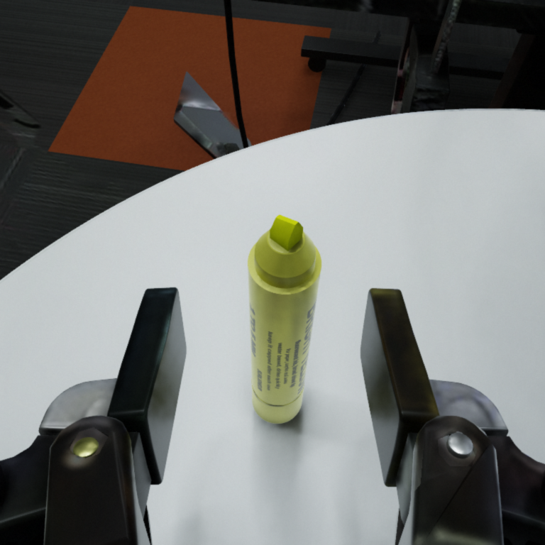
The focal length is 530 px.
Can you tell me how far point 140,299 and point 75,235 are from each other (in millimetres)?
46

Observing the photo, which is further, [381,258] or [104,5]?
[104,5]

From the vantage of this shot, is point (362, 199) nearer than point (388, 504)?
No

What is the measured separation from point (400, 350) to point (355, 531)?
97mm

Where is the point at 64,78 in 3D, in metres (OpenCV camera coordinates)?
(-0.556, -0.520, 1.413)

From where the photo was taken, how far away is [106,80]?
1407 millimetres

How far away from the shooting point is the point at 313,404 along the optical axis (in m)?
0.19

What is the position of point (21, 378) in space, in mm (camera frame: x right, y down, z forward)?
(-94, 40, 197)

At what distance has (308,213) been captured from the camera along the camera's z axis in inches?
9.37

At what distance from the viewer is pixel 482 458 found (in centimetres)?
8.0

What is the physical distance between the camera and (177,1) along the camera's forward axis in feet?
5.25

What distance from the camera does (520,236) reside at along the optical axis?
0.760 ft

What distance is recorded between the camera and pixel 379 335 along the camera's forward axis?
106mm

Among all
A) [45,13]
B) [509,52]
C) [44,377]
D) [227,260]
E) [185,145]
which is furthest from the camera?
[45,13]

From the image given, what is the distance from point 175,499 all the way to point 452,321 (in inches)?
4.84

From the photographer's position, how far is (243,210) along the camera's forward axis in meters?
0.24

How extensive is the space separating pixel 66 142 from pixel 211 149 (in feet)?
1.18
